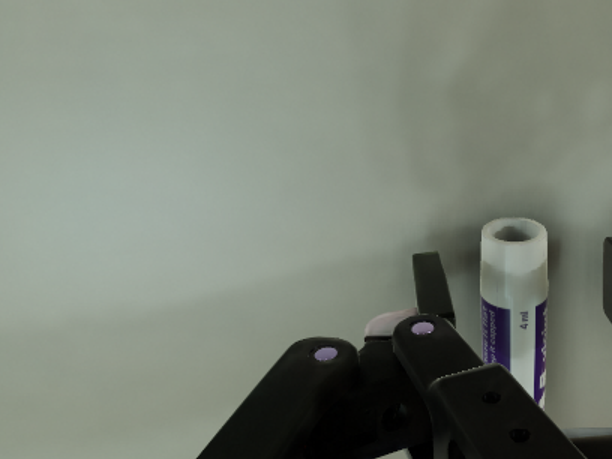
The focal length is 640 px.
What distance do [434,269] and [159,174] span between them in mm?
72

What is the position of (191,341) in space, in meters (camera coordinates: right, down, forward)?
(-0.032, 0.032, 0.195)

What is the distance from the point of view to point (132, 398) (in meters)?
0.208

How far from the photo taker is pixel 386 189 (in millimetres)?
164

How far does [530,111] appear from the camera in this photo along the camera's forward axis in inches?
5.87

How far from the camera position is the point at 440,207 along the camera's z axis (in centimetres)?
16.5

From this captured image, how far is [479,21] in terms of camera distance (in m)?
0.139

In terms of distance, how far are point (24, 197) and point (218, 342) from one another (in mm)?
65

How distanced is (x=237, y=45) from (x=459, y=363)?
0.086m

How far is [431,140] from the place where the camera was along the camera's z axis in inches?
6.11

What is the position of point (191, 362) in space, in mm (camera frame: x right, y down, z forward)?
(-33, 39, 199)

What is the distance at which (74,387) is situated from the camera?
20.7 centimetres

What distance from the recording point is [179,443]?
0.218 metres

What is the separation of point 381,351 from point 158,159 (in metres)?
0.076

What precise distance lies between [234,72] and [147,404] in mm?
112

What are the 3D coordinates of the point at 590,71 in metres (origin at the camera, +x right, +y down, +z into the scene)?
(0.068, -0.038, 0.142)

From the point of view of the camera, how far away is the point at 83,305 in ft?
0.624

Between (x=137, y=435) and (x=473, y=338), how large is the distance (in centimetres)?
11.1
